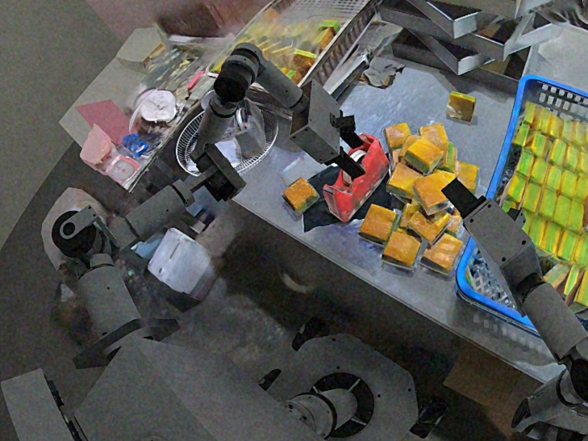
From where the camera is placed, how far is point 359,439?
1.01 metres

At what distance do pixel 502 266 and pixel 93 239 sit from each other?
23.00 inches

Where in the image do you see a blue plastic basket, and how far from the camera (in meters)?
[529, 95], 0.697 meters

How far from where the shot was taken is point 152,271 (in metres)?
1.66

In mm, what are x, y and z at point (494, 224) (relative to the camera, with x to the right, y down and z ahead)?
(215, 8, 318)

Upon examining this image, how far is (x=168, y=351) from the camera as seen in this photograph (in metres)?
0.41

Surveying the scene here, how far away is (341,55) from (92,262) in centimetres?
86.4

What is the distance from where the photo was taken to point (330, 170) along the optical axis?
940mm

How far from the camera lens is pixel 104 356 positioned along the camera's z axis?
1.436ft

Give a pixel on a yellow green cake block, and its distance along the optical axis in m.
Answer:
[574,273], 0.521 m

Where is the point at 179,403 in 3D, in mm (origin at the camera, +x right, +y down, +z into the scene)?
(-120, 201, 314)

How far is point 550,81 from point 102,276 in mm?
1098

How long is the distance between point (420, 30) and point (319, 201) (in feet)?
2.05

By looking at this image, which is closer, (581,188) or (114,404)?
(114,404)

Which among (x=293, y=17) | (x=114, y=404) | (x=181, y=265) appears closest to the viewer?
(x=114, y=404)

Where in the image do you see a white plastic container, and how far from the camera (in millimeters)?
(189, 261), 1647 millimeters

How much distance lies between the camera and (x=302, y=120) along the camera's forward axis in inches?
21.34

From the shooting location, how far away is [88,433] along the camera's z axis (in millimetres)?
326

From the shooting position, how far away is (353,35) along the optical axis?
92.3 cm

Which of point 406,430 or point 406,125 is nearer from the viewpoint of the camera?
point 406,125
